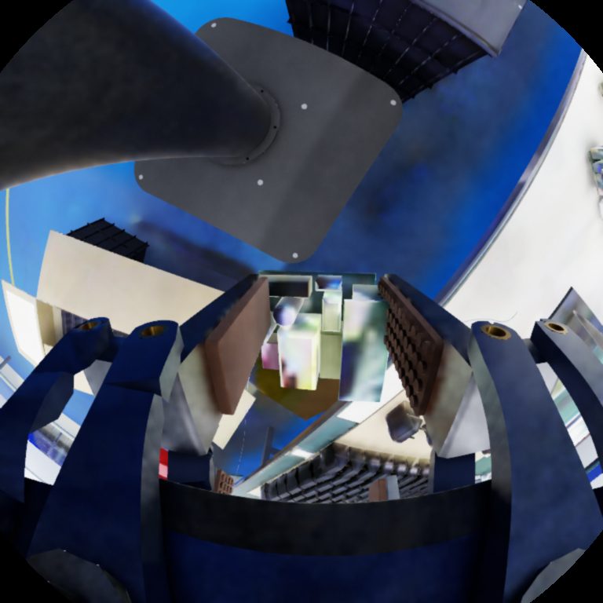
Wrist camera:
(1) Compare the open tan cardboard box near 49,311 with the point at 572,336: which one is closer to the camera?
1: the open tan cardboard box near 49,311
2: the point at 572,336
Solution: 2: the point at 572,336
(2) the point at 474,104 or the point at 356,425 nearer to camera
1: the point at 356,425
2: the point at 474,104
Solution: 1: the point at 356,425
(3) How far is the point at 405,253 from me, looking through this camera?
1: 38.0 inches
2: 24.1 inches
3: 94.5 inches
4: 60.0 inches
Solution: 1: 38.0 inches
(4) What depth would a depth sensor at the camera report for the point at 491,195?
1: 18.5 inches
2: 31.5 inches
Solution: 2: 31.5 inches
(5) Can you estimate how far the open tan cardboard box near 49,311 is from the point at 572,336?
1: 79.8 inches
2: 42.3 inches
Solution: 2: 42.3 inches
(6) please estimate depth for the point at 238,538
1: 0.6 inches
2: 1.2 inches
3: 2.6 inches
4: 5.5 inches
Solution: 1: 0.6 inches
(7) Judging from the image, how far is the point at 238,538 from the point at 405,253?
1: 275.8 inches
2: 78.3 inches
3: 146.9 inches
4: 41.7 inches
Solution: 4: 41.7 inches
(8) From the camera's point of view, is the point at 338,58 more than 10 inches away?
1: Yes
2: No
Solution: 1: Yes
